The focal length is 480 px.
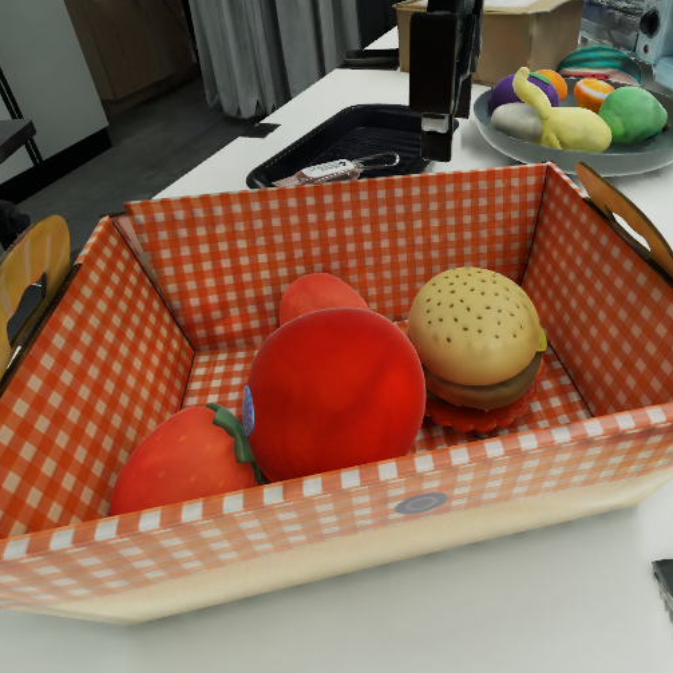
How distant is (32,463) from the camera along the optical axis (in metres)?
0.201

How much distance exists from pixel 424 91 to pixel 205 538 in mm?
233

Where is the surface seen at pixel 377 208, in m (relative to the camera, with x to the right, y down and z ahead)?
(0.028, -0.083, 0.275)

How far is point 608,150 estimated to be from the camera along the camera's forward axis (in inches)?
17.48

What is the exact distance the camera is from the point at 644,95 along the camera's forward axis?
0.408 meters

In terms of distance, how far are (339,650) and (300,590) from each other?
26 millimetres

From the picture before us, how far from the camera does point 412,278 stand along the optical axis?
301 mm

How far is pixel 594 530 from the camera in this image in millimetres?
226

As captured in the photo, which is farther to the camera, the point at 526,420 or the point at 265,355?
the point at 526,420

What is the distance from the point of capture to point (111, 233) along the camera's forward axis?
27.4 cm

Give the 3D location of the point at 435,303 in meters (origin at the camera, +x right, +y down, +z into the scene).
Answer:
(0.051, -0.022, 0.230)

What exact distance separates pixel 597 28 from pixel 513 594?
88.0 centimetres

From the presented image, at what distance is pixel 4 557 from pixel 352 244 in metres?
0.195

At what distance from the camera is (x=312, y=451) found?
0.198m

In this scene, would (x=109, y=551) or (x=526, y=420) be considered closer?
(x=109, y=551)

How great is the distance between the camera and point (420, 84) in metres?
0.247

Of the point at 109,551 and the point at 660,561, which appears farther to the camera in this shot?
the point at 660,561

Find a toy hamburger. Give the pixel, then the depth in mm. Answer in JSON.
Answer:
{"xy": [472, 333], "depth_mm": 215}
